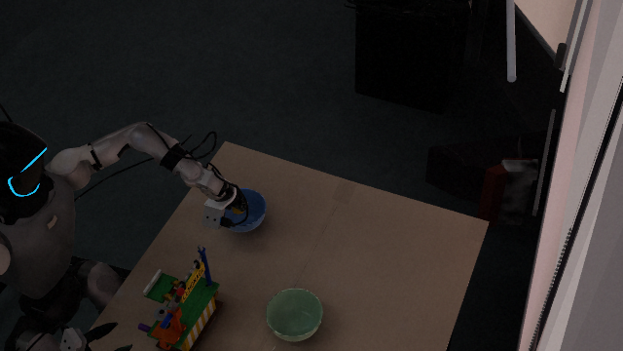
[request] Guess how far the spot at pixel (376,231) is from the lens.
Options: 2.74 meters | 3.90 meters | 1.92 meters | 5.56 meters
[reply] 1.92 meters
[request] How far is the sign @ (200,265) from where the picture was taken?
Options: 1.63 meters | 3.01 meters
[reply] 1.63 meters
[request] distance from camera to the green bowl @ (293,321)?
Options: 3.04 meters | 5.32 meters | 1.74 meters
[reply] 1.74 meters
